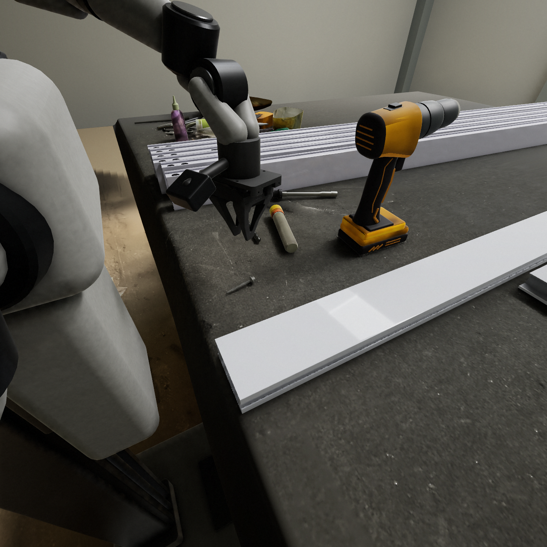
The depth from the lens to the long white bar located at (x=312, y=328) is 36.2 cm.
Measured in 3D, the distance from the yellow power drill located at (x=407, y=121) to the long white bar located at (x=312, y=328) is 32.8 cm.
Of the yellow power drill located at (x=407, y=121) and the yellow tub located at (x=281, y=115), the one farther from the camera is the yellow tub.
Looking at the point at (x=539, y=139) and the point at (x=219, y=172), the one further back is the point at (x=539, y=139).
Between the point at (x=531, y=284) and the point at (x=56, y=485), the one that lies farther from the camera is the point at (x=531, y=284).
